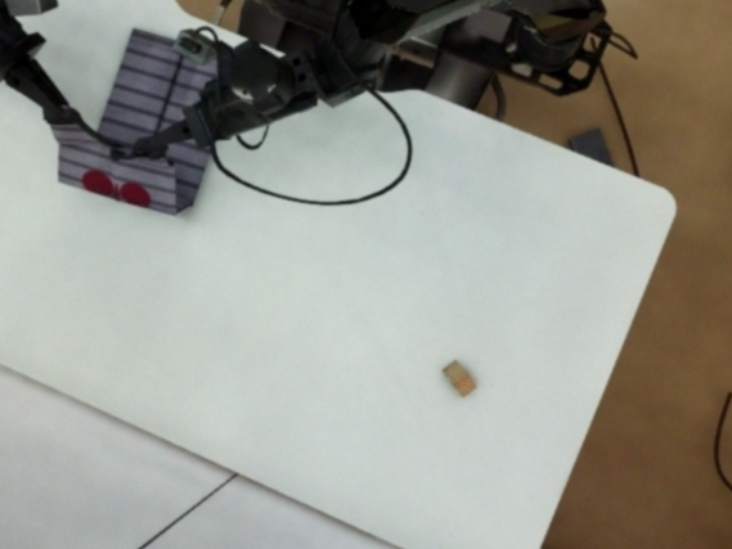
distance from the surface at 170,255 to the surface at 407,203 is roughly 34 cm
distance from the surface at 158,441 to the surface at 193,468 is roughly 10 cm
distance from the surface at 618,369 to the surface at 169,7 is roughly 124 cm
